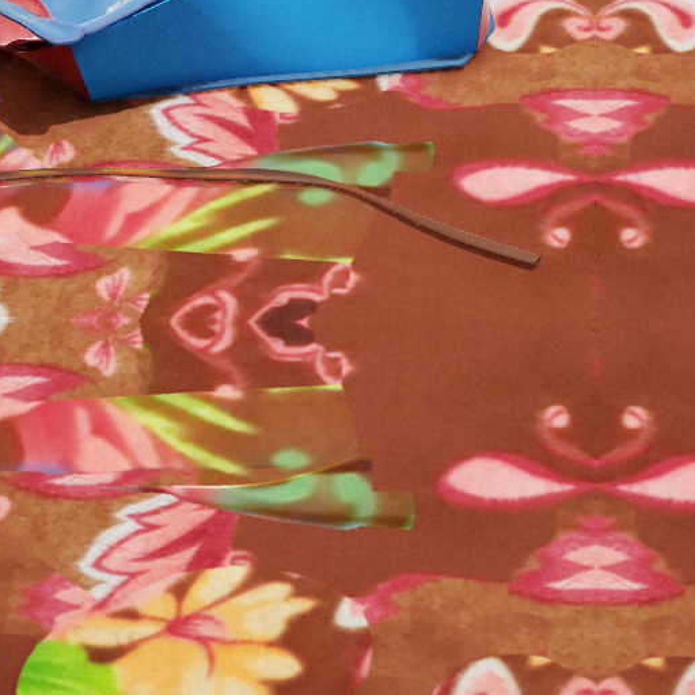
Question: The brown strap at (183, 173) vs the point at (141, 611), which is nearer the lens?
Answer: The point at (141, 611).

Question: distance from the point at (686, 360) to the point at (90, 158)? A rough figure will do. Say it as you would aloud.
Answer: Forty centimetres.

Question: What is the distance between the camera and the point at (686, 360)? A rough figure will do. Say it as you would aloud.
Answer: Two hundred twenty-two centimetres.

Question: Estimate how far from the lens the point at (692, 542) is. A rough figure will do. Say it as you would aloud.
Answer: Two hundred nine centimetres.

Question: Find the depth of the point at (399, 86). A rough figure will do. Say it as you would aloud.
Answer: Two hundred forty-five centimetres.

